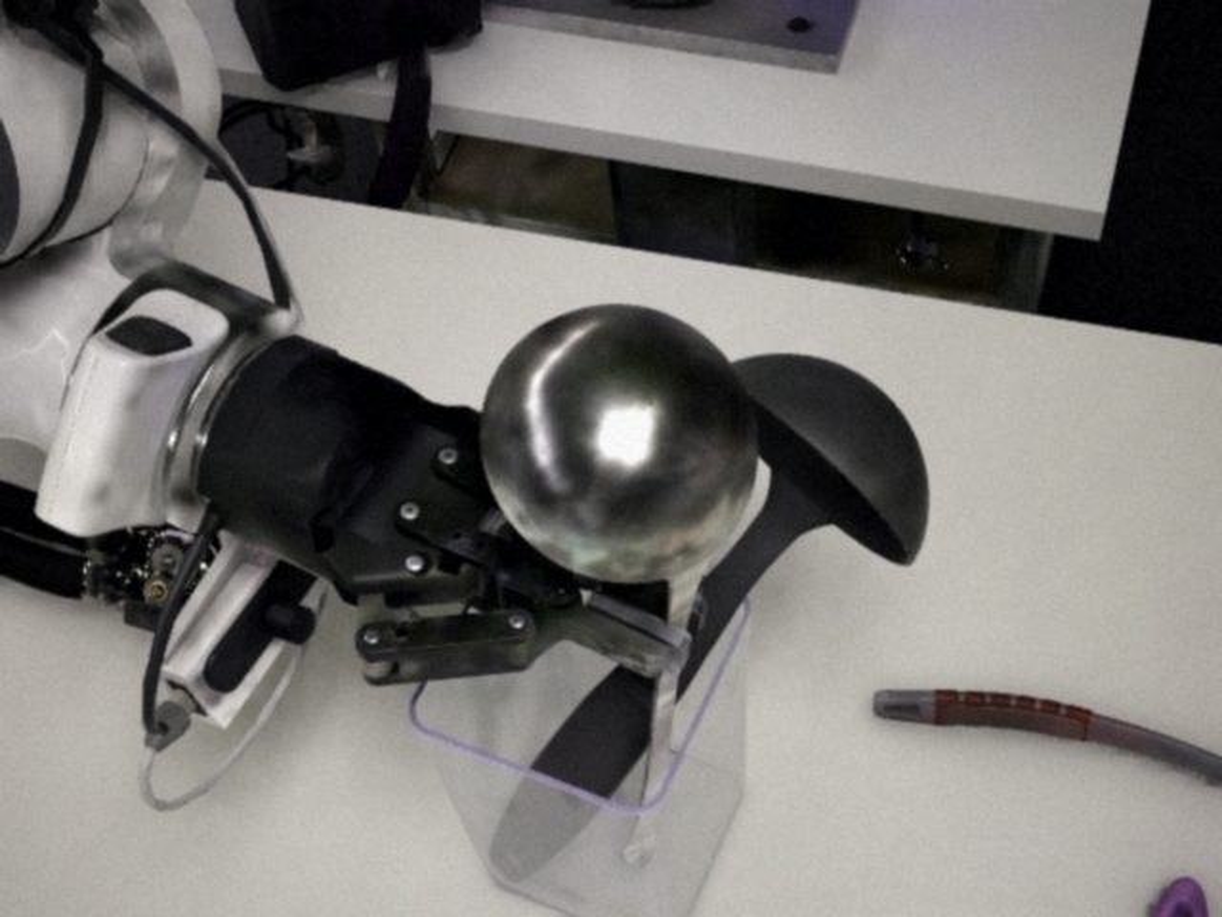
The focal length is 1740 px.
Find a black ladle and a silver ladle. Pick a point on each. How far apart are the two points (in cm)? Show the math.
Black ladle: at (814, 469), depth ≈ 64.9 cm
Silver ladle: at (631, 512), depth ≈ 51.5 cm
Gap across the image ≈ 7.1 cm
Depth gap = 64.9 - 51.5 = 13.4 cm
Total distance = sqrt(gap across the image^2 + depth gap^2) = sqrt(7.1^2 + 13.4^2) = 15.2 cm
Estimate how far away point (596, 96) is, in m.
1.06
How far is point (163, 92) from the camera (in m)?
0.59
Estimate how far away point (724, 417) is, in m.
0.53
